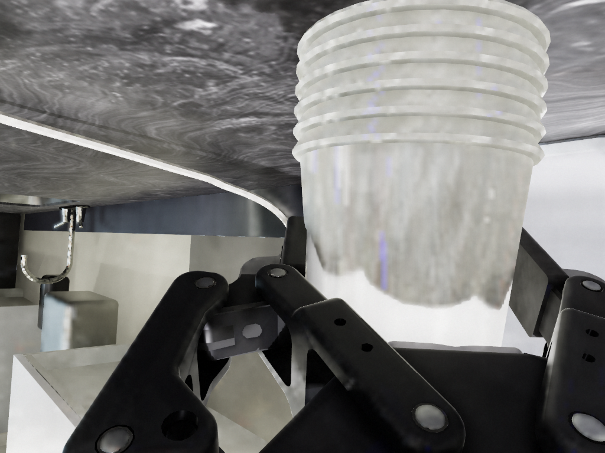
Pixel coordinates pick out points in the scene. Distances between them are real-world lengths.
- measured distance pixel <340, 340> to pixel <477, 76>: 7.7 centimeters.
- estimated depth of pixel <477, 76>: 11.7 centimeters.
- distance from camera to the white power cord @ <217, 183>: 56.4 centimeters.
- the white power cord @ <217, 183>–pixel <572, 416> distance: 51.9 centimeters.
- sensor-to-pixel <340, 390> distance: 8.6 centimeters.
